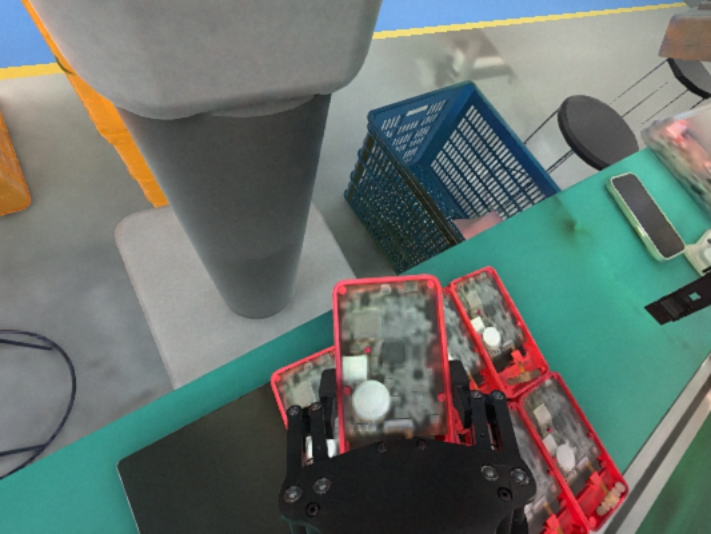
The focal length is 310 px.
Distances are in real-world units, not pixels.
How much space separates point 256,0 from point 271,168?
0.398 ft

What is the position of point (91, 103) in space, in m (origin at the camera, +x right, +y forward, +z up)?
(-0.488, 0.625, 0.305)

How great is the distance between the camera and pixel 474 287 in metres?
0.33

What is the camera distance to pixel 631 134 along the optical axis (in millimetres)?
1102

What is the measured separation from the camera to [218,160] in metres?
0.24

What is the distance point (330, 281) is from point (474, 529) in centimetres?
74.9

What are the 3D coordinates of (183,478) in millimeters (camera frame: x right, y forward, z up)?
(-117, 227, -146)

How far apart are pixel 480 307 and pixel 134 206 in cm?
113.9

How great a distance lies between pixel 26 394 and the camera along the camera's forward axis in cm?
83.7

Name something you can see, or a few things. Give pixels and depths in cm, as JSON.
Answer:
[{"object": "blue crate", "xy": [450, 120], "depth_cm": 118.8}, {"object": "phone", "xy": [656, 224], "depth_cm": 46.3}, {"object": "payment terminal", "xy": [502, 353], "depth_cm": 30.5}]

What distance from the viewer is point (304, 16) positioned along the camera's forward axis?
16.9cm

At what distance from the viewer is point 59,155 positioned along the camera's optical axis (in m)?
1.06

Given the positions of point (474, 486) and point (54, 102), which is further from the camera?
point (54, 102)

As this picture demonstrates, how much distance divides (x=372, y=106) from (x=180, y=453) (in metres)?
1.54

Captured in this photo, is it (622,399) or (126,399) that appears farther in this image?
(126,399)

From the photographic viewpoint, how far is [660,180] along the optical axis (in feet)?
1.74

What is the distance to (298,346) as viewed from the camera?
292mm
